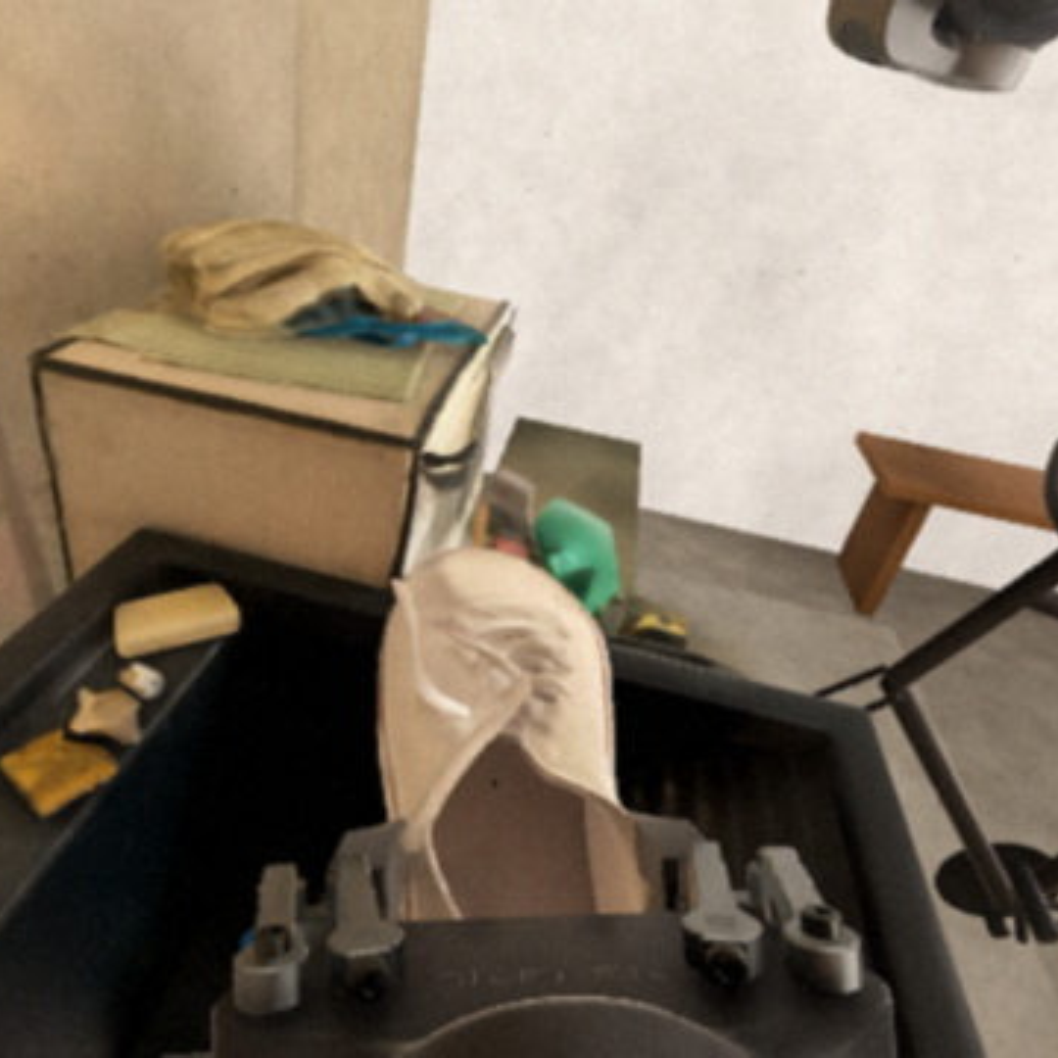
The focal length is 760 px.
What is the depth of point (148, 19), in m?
0.944
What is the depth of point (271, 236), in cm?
65.3
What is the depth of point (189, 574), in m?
0.616
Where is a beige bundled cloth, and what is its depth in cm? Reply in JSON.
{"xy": [257, 263], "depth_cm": 63.2}
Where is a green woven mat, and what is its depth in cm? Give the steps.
Position in the image: (283, 360)
Endpoints: (102, 314), (417, 377)
Size in the image = √((417 − 102)² + (377 − 314)²) = 321 px
Physical size ≈ 28.9 cm
Distance = focal length × physical size / size in the image = 760 × 28.9 / 321 = 68.4 cm
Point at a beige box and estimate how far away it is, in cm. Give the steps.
Position in the image: (204, 465)
Endpoints: (50, 483), (487, 435)
Size in the image = √((487 − 50)² + (483 − 435)²) = 440 px
Physical size ≈ 37.5 cm
Distance = focal length × physical size / size in the image = 760 × 37.5 / 440 = 64.8 cm
